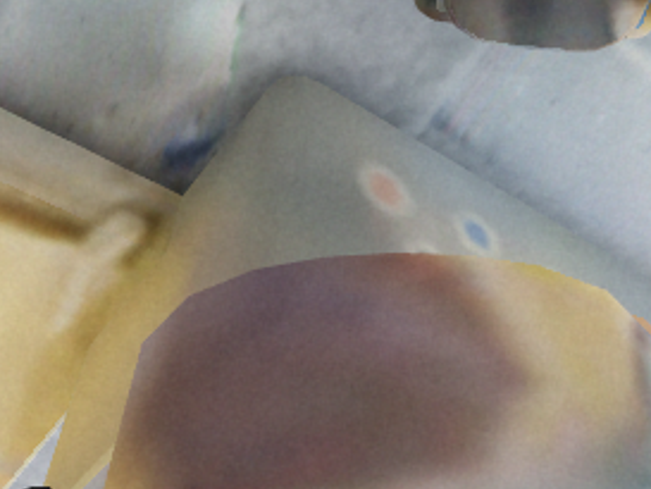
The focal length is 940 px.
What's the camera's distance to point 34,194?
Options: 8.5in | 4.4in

8.5in

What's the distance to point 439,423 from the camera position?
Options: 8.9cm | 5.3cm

8.9cm

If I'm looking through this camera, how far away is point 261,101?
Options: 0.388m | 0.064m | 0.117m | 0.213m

0.213m

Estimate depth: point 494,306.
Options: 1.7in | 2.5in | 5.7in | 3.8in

3.8in

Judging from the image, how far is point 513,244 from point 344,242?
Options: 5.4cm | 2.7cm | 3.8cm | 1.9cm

5.4cm

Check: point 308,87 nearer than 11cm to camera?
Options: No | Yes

No

